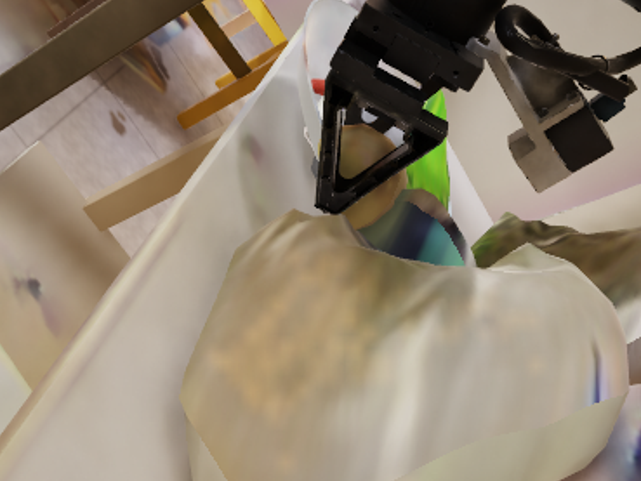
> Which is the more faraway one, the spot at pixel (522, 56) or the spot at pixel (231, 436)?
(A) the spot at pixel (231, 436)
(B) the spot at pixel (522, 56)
(B)
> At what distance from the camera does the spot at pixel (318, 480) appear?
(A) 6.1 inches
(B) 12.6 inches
(B)
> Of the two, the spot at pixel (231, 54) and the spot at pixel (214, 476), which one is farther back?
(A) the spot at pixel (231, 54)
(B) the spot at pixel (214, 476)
(A)
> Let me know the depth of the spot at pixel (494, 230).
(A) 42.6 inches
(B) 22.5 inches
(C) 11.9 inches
(B)
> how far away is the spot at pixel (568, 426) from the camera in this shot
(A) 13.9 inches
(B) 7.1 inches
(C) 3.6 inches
(A)
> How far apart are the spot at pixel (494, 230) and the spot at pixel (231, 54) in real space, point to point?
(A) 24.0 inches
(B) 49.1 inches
(B)
